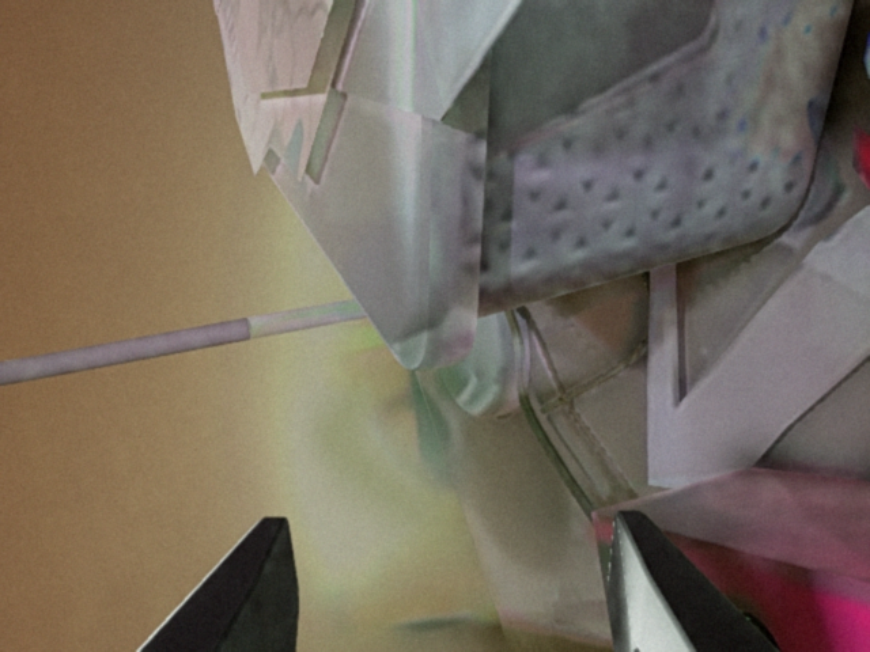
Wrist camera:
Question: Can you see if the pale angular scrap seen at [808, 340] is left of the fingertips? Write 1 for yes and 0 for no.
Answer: 0

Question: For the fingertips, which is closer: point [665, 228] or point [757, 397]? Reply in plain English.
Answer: That would be point [665, 228].

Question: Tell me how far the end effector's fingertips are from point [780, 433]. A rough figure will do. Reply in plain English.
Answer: roughly 17 centimeters

